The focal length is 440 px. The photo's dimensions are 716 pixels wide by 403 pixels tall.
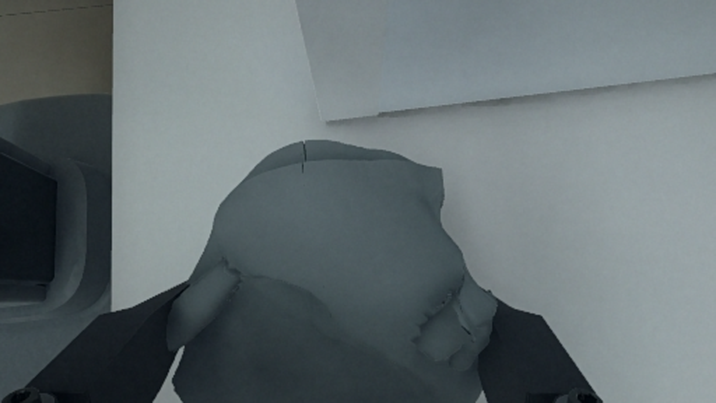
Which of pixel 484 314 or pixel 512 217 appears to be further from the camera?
pixel 512 217

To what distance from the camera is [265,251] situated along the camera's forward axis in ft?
0.376

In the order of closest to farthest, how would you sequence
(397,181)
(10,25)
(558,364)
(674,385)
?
(558,364) → (397,181) → (674,385) → (10,25)

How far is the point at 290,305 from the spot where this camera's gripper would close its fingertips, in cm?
2.4

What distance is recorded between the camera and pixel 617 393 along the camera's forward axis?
21.9 centimetres

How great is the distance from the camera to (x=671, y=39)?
0.198 metres

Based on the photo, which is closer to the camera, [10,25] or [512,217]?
[512,217]

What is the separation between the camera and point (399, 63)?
189 mm

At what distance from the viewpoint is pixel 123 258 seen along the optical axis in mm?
234

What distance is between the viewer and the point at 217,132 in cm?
24.9

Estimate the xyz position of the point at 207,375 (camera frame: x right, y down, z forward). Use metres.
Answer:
(-0.043, 0.050, 0.126)

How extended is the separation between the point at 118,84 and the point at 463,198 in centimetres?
20.9

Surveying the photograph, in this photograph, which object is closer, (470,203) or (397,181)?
(397,181)

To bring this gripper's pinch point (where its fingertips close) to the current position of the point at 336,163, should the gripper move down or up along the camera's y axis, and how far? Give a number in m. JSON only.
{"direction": "up", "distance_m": 0.033}

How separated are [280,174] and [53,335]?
0.749 meters

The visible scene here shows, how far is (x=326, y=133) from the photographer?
248 mm

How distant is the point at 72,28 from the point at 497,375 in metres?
1.320

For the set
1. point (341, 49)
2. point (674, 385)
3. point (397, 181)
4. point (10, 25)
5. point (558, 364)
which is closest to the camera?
point (558, 364)

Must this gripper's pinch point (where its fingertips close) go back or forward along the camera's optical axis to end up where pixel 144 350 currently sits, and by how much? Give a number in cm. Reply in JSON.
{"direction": "back", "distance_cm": 4.3}

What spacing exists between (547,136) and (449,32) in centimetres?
10.9

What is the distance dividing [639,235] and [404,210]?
0.617ft

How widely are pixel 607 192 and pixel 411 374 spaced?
18.1 cm

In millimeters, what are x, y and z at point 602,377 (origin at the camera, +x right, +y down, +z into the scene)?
(123, 88, 221)

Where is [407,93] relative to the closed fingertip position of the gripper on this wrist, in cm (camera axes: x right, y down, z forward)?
(3.4, -7.7, 7.5)

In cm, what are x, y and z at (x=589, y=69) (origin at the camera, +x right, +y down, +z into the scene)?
(11.5, -6.5, 21.7)

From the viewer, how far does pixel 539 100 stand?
0.826 ft

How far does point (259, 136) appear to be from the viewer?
0.814ft
